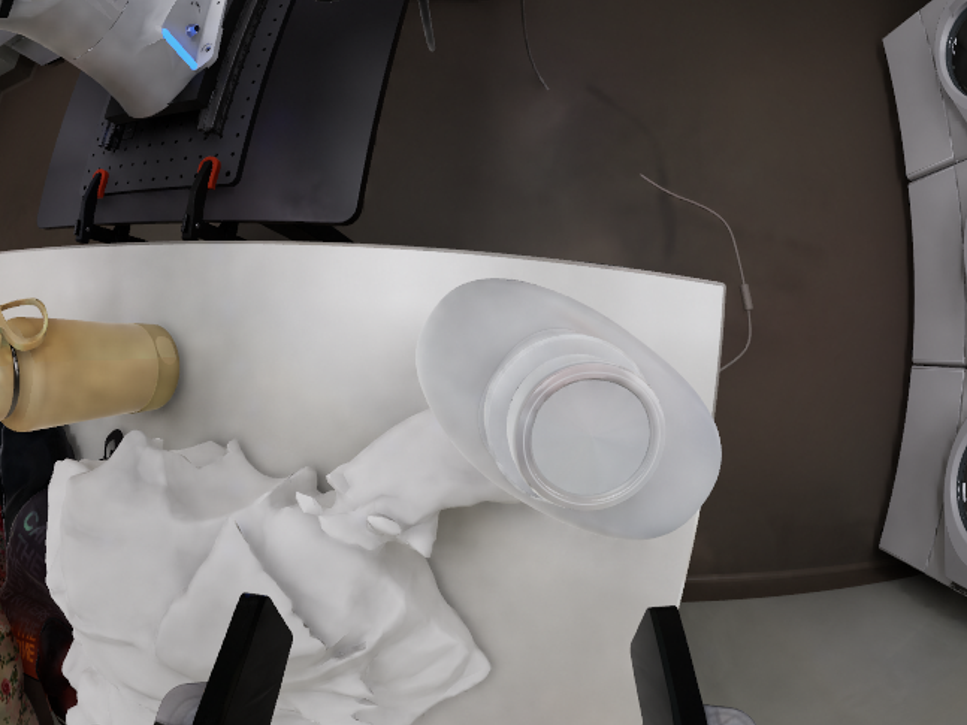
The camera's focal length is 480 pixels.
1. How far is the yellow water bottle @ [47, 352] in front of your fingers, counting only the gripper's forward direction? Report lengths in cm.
14.9
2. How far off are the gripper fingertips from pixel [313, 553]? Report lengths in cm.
24.3
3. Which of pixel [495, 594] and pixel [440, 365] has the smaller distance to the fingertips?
pixel [440, 365]
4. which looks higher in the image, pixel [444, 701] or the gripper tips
the gripper tips
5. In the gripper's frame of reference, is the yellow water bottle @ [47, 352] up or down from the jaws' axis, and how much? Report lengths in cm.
down 1.2
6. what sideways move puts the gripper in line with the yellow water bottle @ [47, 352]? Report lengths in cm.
left 33.1
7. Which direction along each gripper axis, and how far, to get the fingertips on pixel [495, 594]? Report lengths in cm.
right 0.3 / down 31.3 / forward 19.4
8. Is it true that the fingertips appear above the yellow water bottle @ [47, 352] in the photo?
no
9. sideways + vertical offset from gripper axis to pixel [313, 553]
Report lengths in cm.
left 12.4 / down 16.7
